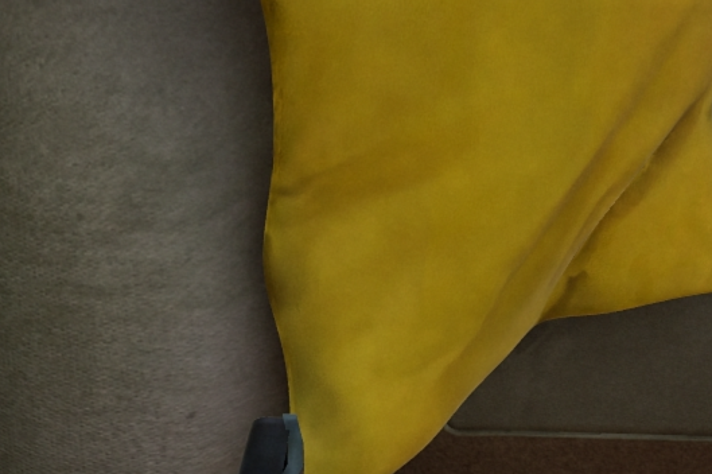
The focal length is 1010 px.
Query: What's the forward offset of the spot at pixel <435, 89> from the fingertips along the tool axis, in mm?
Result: 355 mm
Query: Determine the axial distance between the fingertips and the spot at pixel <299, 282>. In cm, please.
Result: 35.9 cm
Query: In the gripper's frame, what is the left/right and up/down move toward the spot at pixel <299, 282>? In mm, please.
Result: 65 mm left; 83 mm down
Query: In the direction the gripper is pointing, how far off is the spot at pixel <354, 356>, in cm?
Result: 36.7 cm
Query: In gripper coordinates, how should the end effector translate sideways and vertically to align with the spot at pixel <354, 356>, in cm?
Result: 3.6 cm left; 12.8 cm down
